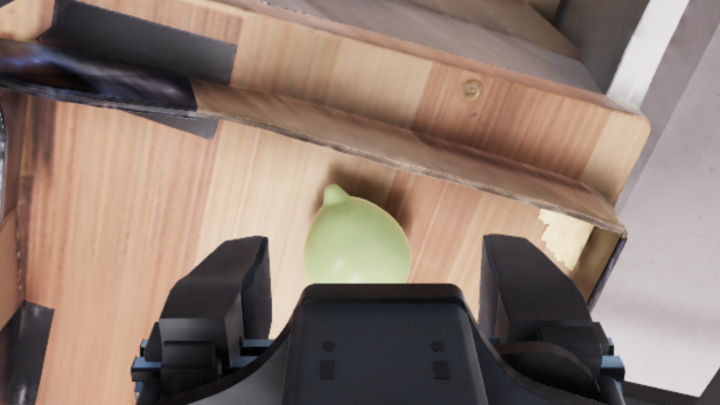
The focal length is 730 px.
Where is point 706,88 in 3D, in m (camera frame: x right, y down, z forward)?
(0.371, -0.122, 0.787)

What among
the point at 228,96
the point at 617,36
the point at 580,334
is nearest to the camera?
the point at 580,334

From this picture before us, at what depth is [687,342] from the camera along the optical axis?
95.6cm

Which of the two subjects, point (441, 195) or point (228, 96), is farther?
point (441, 195)

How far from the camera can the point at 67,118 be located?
235 millimetres

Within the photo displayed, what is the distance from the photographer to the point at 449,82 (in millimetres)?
229

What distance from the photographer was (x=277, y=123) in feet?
0.698

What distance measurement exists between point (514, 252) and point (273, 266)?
113mm

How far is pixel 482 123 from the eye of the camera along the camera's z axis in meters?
0.235

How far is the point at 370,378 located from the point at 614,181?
0.168 meters

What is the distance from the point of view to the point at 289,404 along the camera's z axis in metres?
0.099

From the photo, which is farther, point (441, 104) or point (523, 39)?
point (523, 39)

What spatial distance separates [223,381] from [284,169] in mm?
121

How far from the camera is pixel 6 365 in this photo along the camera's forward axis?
27.1 centimetres

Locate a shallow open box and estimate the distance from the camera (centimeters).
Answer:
(22, 69), 20.8 centimeters

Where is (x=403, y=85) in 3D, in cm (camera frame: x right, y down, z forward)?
(1.3, -3.6, 22.9)

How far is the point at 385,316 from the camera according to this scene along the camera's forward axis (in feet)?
0.380

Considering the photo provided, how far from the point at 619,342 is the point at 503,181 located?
2.653ft
